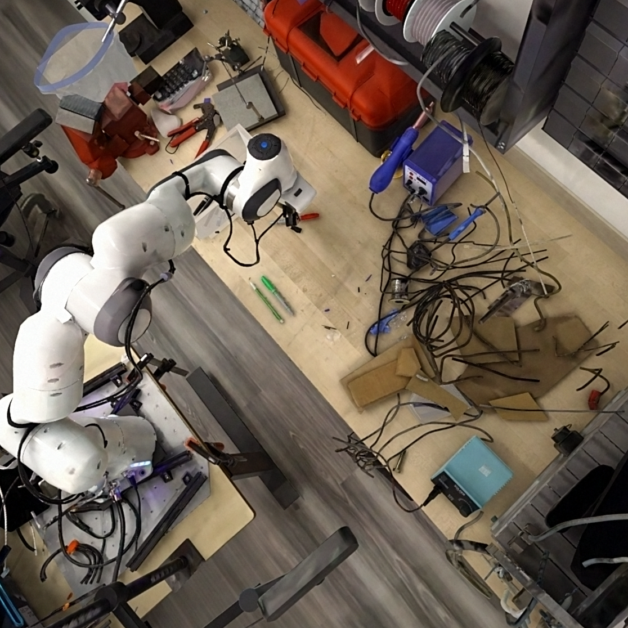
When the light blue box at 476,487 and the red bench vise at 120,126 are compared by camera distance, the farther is the red bench vise.
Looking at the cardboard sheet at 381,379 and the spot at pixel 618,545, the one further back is the cardboard sheet at 381,379.
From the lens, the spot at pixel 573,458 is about 1.12 m away.
